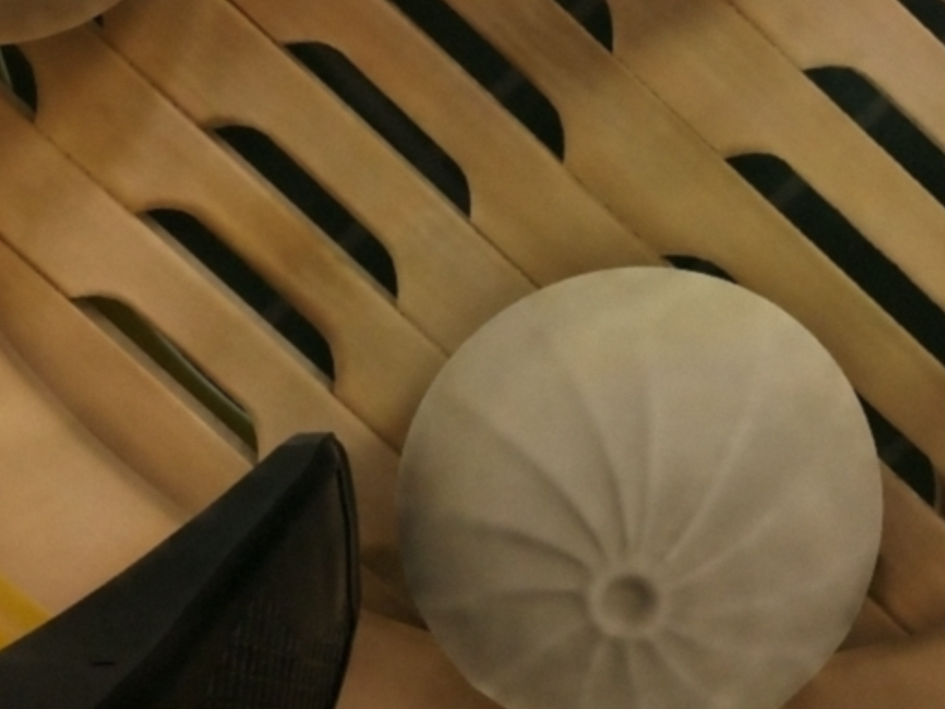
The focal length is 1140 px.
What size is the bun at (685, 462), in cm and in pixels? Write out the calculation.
Real span ≈ 4.9 cm
Edge pixels: (467, 681), (812, 336)
Span in pixels = sqrt((812 - 467)^2 + (681 - 336)^2) = 488 px
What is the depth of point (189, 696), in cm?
7.7
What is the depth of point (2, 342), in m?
0.146
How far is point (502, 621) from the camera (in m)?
0.106
